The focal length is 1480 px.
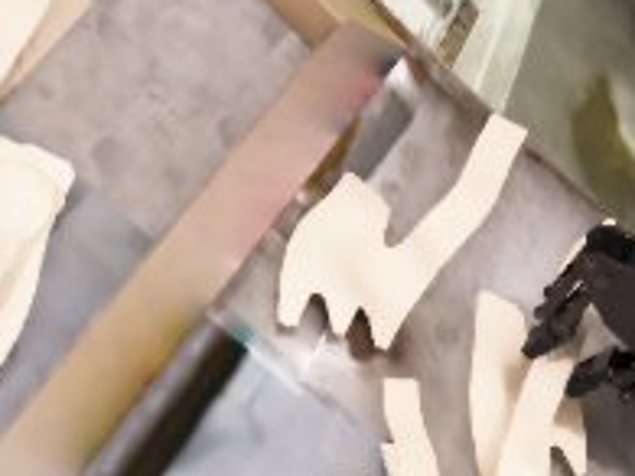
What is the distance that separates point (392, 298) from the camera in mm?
757

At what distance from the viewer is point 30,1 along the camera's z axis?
68.1 centimetres

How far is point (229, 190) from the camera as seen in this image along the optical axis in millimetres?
686

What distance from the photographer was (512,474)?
680mm

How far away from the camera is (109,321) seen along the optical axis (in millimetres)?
610

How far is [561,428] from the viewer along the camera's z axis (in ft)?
2.534

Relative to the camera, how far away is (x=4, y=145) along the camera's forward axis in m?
0.642

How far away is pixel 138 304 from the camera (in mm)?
623
